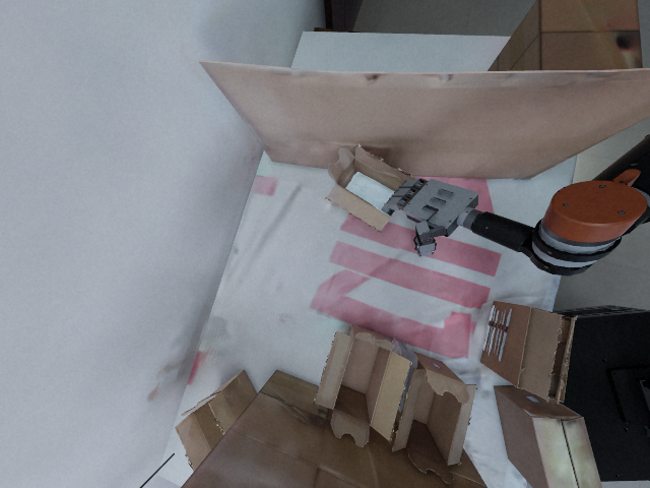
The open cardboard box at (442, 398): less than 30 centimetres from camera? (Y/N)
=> N
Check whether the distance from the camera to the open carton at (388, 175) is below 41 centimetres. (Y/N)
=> N
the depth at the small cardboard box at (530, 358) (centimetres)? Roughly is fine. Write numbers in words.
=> Fifty-two centimetres
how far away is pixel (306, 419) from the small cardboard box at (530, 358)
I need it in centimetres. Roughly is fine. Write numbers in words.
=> Sixty-one centimetres
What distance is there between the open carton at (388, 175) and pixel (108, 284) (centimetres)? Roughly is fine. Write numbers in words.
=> Seventy-five centimetres
